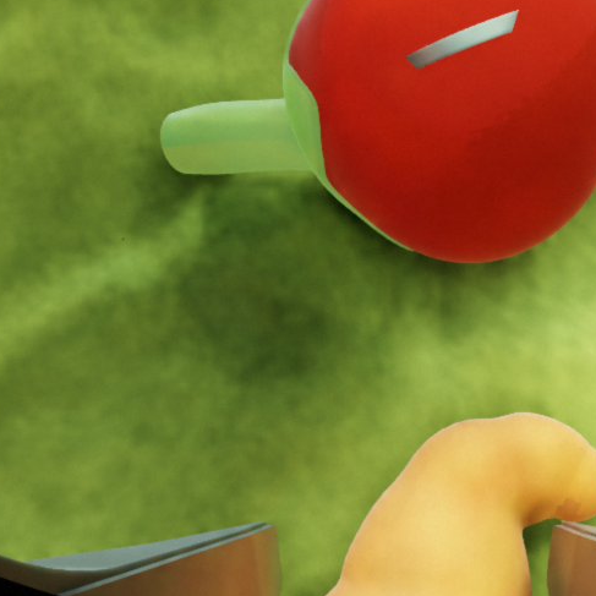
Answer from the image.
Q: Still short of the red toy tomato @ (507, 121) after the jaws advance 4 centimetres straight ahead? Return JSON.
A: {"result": false}
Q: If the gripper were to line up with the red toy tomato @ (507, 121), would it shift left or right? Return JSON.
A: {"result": "right"}
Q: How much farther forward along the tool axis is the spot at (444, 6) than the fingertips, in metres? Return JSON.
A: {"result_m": 0.027}
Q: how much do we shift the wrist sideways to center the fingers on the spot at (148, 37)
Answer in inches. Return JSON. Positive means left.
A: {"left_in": 2.0}
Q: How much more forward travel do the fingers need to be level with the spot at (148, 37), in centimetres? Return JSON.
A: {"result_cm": 8.8}
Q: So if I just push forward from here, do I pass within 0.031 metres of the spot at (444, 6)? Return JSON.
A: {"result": false}
